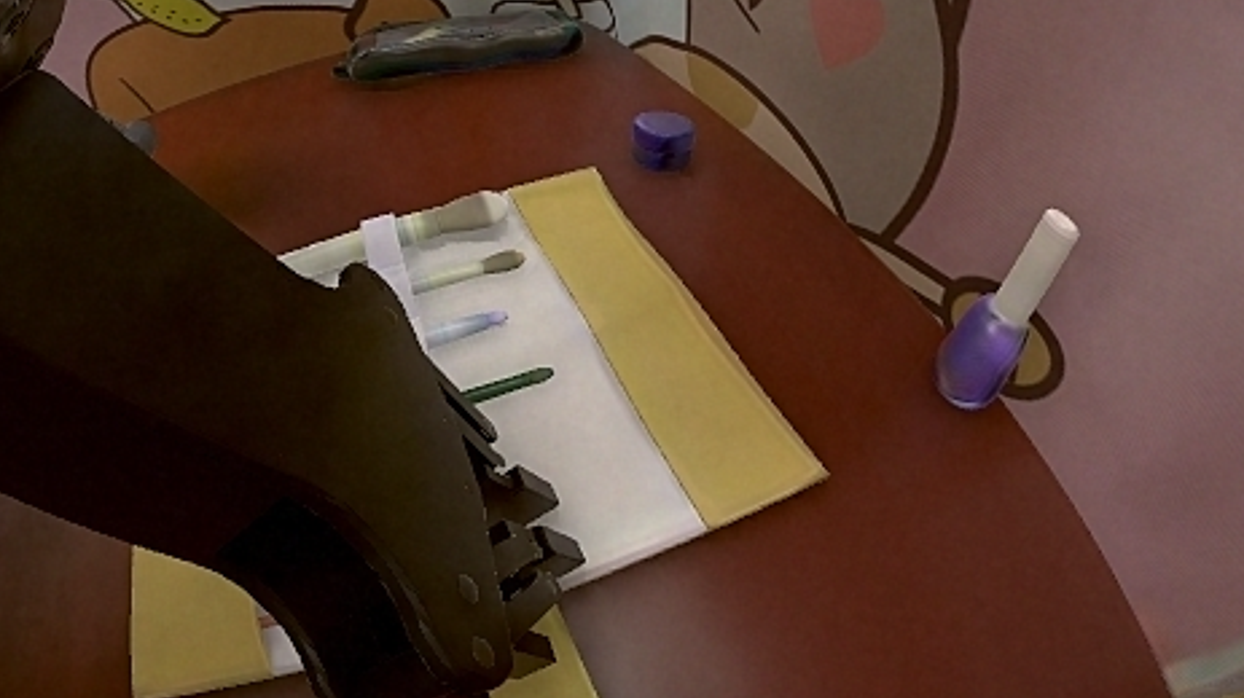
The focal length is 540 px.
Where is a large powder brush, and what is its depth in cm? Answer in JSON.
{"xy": [490, 205], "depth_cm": 22.8}
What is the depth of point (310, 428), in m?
0.06
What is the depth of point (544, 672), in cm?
12.0
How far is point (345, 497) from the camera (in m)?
0.06
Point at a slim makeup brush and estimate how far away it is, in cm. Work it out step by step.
Pixel: (450, 277)
Edges: (411, 285), (523, 256)
Apparent span = √((523 − 411)² + (285 − 256)²) = 116 px
Physical span ≈ 4.6 cm
Distance from the camera = focal length × physical span / apparent span = 540 × 4.6 / 116 = 21.4 cm
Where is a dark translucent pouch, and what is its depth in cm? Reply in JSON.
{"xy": [398, 38], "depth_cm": 39.5}
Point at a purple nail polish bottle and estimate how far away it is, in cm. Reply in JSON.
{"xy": [982, 336], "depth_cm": 16.0}
